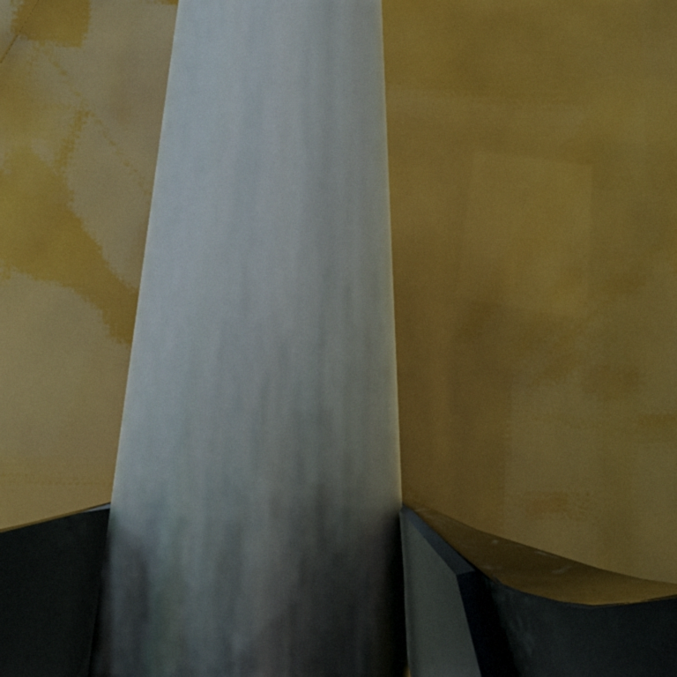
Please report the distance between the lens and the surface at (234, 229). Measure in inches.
3.4 in

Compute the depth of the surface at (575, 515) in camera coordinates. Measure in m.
0.185 m

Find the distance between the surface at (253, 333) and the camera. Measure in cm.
8.0 cm

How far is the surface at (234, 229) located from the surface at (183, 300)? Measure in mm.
17 mm

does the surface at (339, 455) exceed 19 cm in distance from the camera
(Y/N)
N

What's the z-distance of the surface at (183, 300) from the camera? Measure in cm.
8.4 cm

